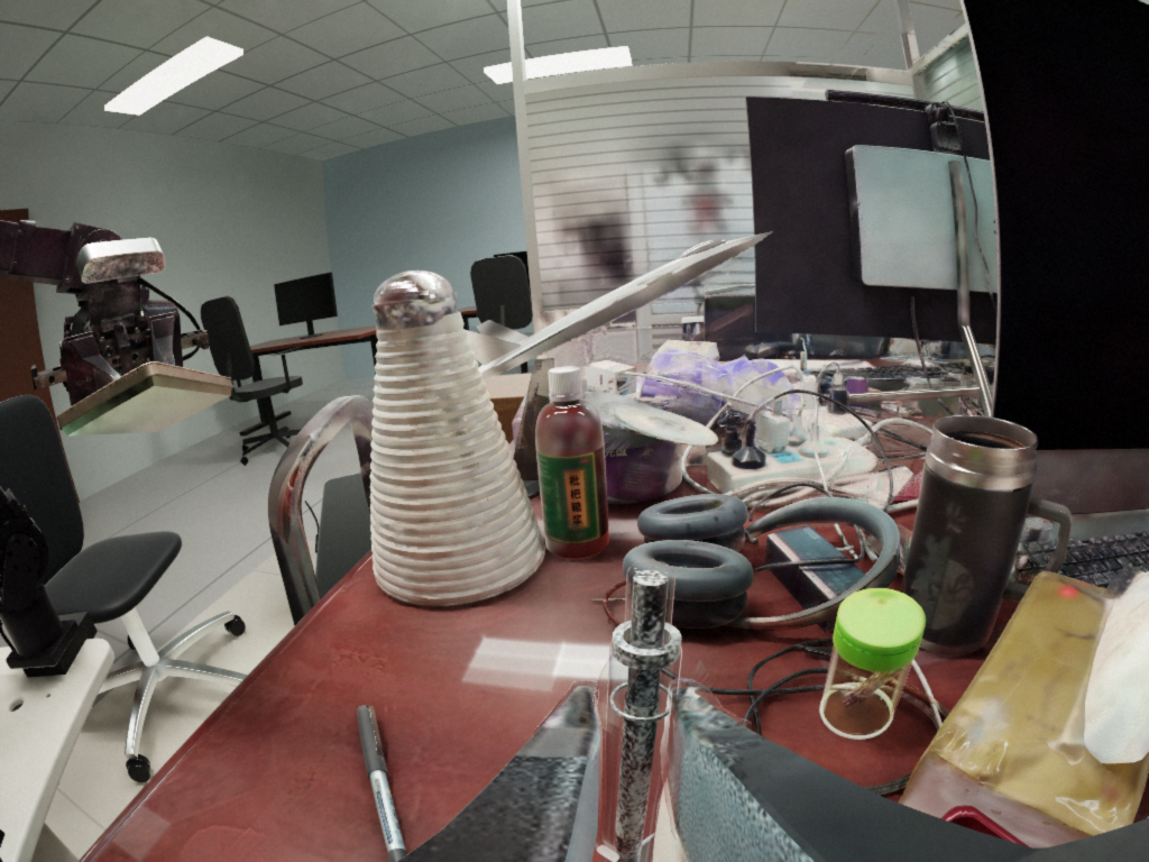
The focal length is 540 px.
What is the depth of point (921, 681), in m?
0.27
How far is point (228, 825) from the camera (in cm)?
20.1
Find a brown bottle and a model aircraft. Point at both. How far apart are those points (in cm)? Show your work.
Brown bottle: pixel (567, 471), depth ≈ 45.7 cm
Model aircraft: pixel (489, 350), depth ≈ 58.7 cm
Offset across the image ≈ 15.1 cm
Depth offset = 58.7 - 45.7 = 13.0 cm
Distance = sqrt(offset across the image^2 + depth offset^2) = sqrt(15.1^2 + 13.0^2) = 19.9 cm
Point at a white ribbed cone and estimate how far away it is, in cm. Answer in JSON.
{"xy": [438, 521], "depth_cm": 41.1}
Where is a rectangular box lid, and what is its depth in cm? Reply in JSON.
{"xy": [154, 407], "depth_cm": 29.7}
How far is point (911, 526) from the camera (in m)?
0.46
